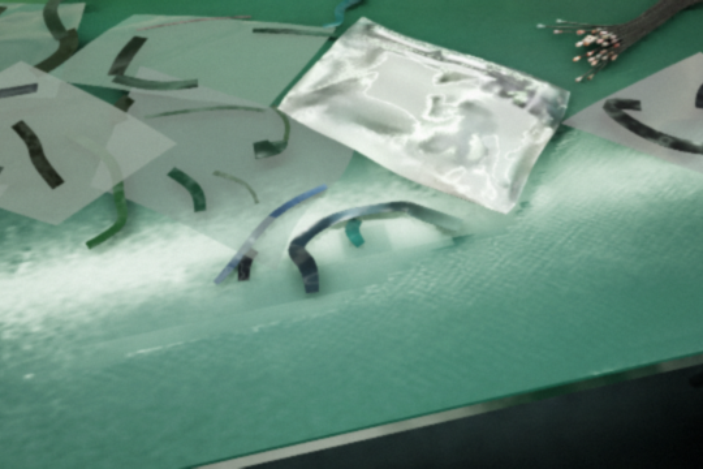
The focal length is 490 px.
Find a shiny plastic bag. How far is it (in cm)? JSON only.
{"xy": [423, 90], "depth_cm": 29.1}
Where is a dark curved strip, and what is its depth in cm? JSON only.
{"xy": [417, 210], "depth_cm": 25.5}
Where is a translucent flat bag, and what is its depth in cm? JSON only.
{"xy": [684, 119], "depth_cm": 27.7}
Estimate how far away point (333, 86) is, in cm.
29.3
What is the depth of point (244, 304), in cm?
23.5
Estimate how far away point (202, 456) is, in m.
0.201
